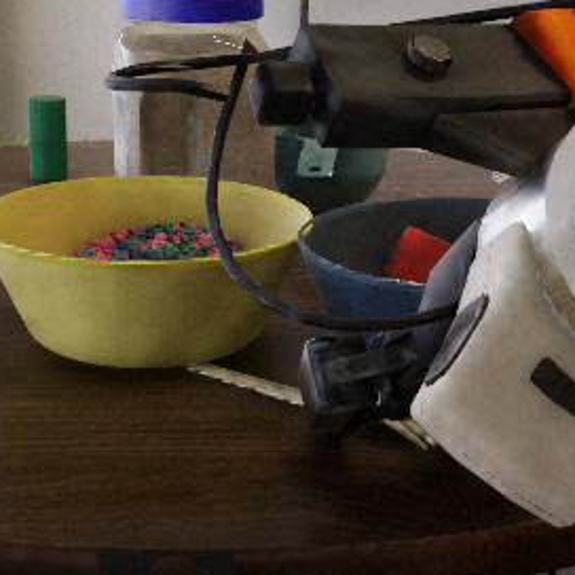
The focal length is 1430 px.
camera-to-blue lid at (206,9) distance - 35.7 inches
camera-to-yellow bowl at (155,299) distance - 26.8 inches
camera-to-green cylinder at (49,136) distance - 43.0 inches
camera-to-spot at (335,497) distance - 22.7 inches
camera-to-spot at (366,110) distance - 18.8 inches
